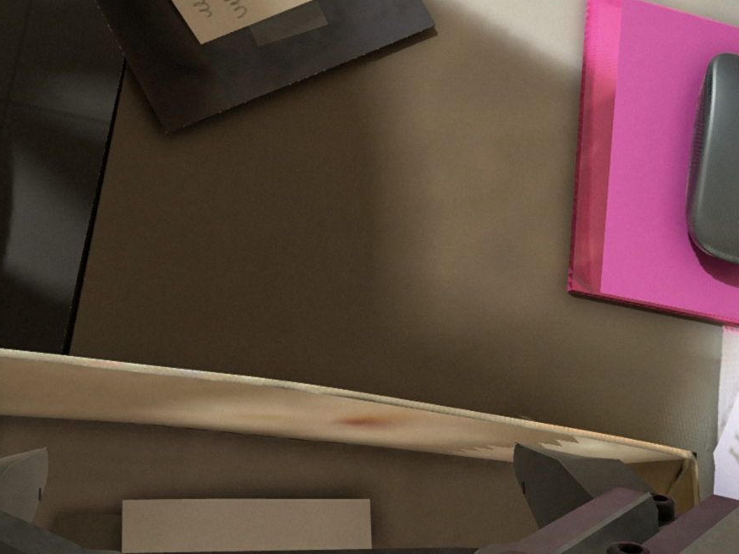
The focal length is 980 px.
> The surface at (x=134, y=240) sideways from the fingers: how far? Tell me briefly.
Approximately 52 mm to the left.
> Tell me how to nudge the arm so it's aiming right at the surface at (x=572, y=180). Tell me briefly.
It needs 142 mm to the right and 57 mm up.
> In the photo, does the surface at (x=692, y=145) appear to the left of the hand?
No.
